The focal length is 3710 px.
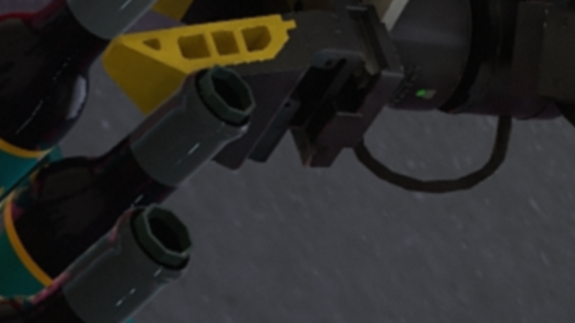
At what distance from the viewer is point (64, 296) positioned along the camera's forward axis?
1.226 m

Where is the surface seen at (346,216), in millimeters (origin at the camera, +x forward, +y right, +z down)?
(3242, 52, 48)

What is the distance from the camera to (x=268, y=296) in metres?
3.092

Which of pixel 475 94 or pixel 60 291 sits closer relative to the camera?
pixel 60 291

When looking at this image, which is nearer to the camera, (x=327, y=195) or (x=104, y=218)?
(x=104, y=218)

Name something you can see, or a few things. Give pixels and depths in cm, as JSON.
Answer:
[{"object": "dark glass bottle", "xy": [34, 94], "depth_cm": 133.7}]

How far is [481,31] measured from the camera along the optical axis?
54.92 inches

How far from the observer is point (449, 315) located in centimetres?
325.8

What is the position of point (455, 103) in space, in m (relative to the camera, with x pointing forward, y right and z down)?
(1.407, 0.064, -0.022)

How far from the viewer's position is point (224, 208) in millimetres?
3124

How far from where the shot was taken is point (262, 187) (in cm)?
318.1

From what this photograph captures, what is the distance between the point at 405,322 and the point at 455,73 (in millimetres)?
1827

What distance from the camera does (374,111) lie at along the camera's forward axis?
134.8cm

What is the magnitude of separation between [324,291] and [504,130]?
174.0cm

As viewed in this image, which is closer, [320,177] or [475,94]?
[475,94]

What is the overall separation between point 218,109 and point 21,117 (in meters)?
0.092

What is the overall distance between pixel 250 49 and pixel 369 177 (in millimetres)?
1970

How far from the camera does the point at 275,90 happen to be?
1.325 meters
